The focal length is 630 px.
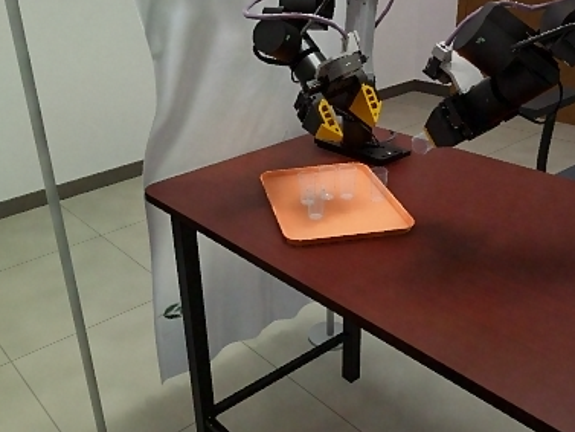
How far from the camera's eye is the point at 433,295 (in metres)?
0.85

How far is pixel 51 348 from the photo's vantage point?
1.95 m

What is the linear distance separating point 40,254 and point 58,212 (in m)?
1.42

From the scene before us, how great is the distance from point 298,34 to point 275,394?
1.10 m

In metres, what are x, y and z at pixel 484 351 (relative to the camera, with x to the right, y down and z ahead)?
(0.226, 0.157, 0.742)

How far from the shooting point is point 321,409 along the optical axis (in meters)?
1.70

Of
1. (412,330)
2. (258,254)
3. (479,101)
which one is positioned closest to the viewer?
(412,330)

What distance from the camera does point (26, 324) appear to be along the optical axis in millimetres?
2075

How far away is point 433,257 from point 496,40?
322 mm

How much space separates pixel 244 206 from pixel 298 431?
773 millimetres

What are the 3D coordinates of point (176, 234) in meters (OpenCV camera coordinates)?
(-0.223, 0.037, 1.236)

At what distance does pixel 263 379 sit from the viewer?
5.104 ft

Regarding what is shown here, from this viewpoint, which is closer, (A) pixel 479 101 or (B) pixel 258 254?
(A) pixel 479 101

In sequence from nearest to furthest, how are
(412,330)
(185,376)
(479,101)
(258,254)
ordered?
(412,330) < (479,101) < (258,254) < (185,376)

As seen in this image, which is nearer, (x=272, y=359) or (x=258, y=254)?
(x=258, y=254)

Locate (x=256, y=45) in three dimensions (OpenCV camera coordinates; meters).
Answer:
(-0.048, -0.262, 0.963)

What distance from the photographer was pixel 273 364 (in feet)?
6.14

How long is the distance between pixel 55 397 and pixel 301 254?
44.96 inches

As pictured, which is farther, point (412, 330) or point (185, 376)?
point (185, 376)

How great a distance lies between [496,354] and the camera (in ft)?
2.42

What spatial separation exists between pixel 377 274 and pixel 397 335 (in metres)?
0.14

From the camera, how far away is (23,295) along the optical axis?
7.349 ft

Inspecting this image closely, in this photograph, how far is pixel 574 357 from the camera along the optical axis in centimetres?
73.0
